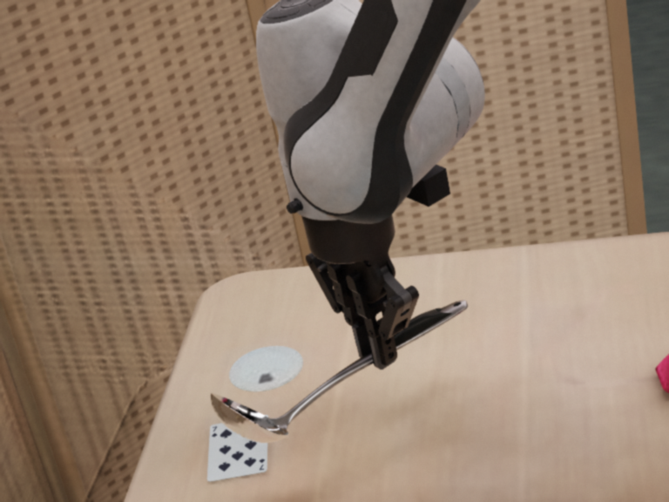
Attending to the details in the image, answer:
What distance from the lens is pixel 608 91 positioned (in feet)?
6.657

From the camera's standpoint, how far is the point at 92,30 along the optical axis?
174.9 cm

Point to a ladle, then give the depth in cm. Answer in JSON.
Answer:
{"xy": [244, 427], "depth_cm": 115.3}

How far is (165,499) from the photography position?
1.292 metres

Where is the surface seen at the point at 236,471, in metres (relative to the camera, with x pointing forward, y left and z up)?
(1.305, 0.091, -0.205)

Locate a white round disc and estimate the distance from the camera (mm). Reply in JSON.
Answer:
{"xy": [256, 377], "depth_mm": 1429}

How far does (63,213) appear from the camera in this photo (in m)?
1.782

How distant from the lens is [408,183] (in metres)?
0.995

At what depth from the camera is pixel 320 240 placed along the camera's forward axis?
3.811 ft

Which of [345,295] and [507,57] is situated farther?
[507,57]

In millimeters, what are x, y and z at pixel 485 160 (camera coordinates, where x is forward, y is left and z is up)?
(2058, -222, 133)

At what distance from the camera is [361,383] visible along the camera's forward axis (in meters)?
1.392

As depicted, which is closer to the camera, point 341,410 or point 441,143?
point 441,143

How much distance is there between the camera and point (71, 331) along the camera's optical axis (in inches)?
72.17

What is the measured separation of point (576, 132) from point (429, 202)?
36.54 inches

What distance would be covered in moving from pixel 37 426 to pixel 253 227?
1.378 ft

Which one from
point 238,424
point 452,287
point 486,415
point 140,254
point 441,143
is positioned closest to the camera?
point 441,143

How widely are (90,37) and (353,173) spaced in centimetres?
86.5

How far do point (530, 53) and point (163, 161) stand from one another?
1.791 feet
